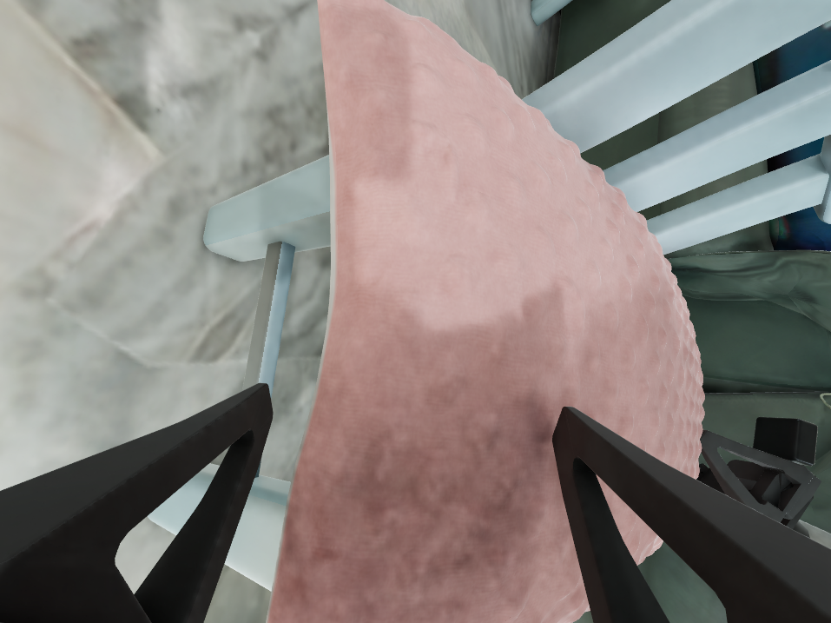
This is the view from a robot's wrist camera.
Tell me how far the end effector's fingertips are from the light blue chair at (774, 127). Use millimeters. Approximately 269 millimeters
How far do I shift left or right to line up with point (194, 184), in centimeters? Left 24.0 centimeters
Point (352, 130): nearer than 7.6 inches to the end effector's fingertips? Yes
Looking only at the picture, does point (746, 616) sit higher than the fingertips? No
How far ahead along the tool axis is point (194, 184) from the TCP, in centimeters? Approximately 31.6 centimeters
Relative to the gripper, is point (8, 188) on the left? Yes
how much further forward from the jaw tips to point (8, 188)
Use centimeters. Approximately 19.9 centimeters
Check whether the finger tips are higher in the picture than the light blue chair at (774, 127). No
